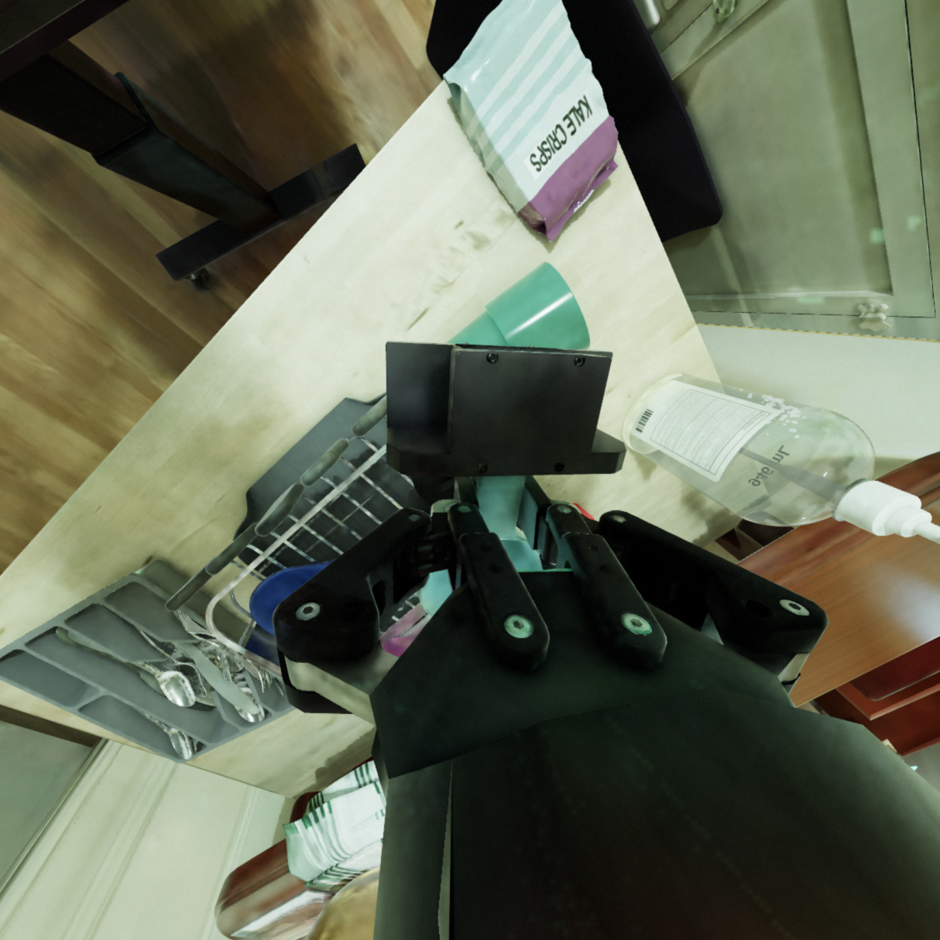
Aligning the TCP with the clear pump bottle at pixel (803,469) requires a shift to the right.
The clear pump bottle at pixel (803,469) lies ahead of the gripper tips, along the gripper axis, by 5 cm.
